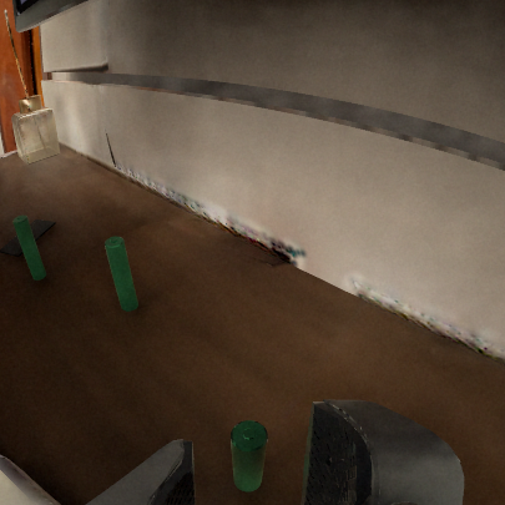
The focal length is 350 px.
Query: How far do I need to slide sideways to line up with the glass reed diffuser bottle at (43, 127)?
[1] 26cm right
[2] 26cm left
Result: [2] 26cm left
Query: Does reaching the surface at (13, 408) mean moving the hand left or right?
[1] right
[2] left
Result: [2] left
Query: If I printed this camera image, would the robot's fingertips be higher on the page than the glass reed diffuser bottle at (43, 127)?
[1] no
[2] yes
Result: [1] no
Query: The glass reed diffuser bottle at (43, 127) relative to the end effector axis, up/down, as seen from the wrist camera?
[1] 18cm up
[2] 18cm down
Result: [1] 18cm up
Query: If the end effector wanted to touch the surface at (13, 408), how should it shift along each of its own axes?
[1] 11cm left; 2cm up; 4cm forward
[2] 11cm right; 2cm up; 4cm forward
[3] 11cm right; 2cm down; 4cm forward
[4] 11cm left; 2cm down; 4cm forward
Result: [4] 11cm left; 2cm down; 4cm forward
